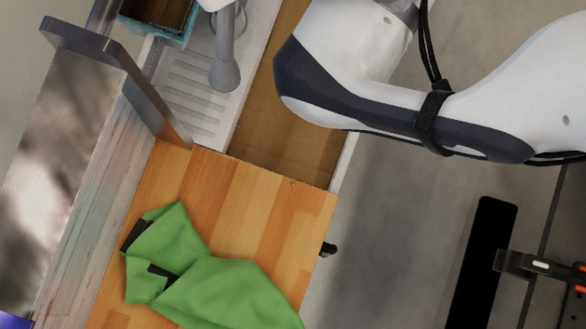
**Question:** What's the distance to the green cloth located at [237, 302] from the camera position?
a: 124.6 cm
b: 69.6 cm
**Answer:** a

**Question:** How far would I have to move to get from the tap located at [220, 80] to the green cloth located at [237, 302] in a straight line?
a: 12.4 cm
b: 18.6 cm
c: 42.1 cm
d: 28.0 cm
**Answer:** d

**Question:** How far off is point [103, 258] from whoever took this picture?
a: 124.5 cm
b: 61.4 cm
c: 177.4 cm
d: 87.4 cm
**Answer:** a

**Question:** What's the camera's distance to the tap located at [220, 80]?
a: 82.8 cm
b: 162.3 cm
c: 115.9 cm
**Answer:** c

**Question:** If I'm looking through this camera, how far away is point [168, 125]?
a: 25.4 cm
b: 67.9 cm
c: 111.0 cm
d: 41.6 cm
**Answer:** c

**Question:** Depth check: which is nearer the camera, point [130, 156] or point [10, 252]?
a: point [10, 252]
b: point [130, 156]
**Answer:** a

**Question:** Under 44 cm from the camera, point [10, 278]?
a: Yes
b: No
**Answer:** b

